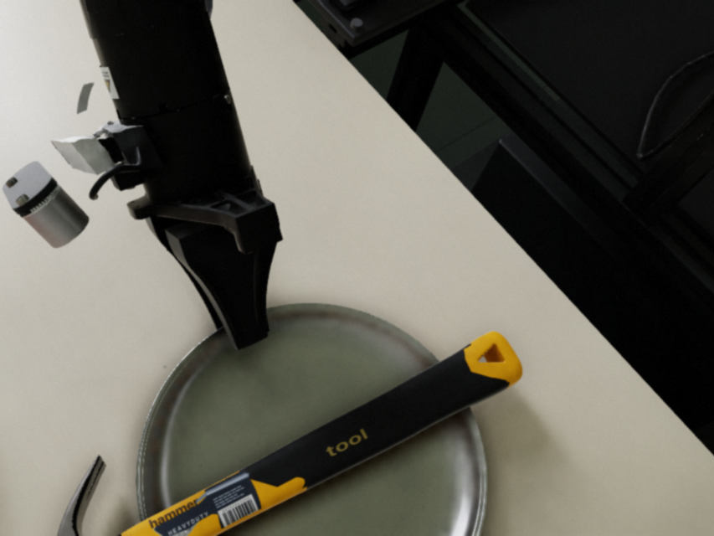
What is the distance between the spot at pixel (552, 58) and the spot at pixel (141, 168), measured point to point (inches)? Leave out the unit.
Answer:
16.6
The spot at pixel (680, 121) vs the spot at pixel (436, 291): is the first one nearer the camera? Yes or no?
Answer:
No
The spot at pixel (552, 58): less than 10 inches from camera? Yes or no?
Answer:
No
